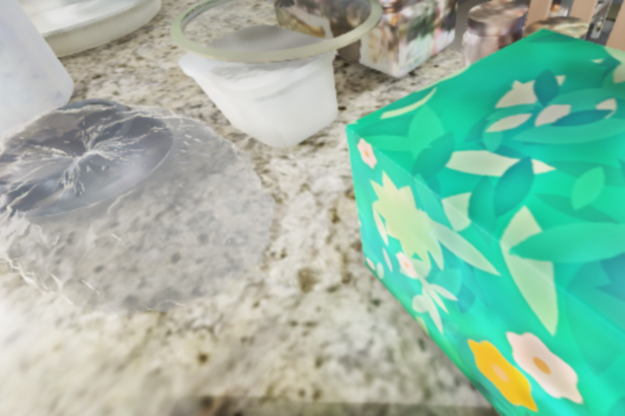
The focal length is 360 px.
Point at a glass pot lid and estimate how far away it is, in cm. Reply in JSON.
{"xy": [266, 27], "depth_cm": 24.9}
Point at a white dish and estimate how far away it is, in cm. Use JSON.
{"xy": [134, 3], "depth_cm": 48.4}
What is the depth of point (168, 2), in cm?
60.0
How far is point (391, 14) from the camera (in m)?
0.305
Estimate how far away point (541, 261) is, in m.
0.085
